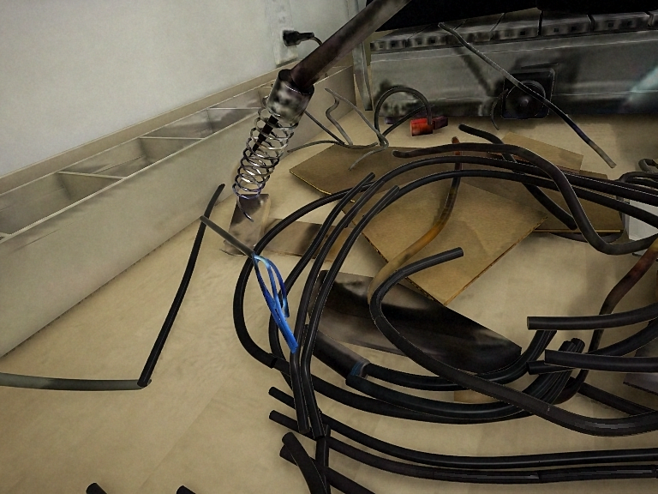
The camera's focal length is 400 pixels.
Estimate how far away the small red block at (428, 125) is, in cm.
55.1
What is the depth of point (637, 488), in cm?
15.9
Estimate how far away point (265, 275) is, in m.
0.319
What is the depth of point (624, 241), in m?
0.293
